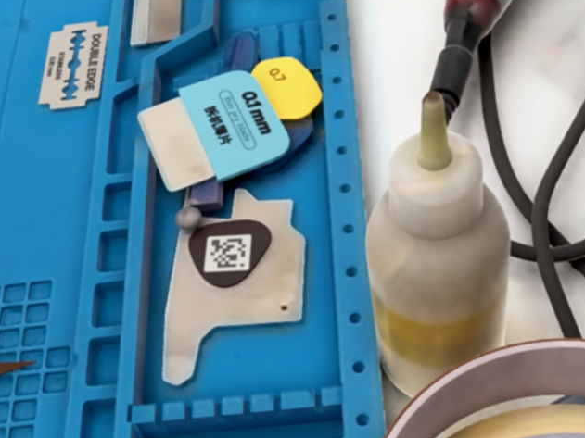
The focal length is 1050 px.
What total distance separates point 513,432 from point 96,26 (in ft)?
0.73

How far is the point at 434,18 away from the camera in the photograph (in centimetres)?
36.8

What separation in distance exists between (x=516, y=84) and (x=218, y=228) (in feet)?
0.36

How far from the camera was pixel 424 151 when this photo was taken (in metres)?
0.22

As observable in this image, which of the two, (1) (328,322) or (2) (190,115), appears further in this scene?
(2) (190,115)

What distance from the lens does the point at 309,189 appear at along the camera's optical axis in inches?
12.82

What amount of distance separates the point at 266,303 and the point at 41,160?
100 mm

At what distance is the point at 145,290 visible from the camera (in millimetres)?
305

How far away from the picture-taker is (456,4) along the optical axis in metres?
0.34

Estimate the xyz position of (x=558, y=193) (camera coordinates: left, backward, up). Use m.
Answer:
(-0.079, -0.315, 0.007)

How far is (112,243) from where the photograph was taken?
0.32 metres

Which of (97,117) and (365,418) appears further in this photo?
(97,117)

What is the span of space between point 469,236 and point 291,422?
7.9 cm

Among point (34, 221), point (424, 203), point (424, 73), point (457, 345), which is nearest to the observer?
point (424, 203)

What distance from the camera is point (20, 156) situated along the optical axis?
0.35 meters

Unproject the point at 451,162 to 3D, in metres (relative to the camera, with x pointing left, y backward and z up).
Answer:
(-0.033, -0.220, 0.012)

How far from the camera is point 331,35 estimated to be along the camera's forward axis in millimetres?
352

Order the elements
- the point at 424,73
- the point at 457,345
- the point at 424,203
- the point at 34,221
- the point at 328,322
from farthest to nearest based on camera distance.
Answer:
the point at 424,73 > the point at 34,221 > the point at 328,322 > the point at 457,345 > the point at 424,203

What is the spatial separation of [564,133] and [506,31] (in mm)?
49

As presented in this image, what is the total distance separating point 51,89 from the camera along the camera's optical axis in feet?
1.20

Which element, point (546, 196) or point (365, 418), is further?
point (546, 196)

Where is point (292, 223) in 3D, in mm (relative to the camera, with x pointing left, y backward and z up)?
(0, -318, -1)

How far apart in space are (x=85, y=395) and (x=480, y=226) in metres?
0.12
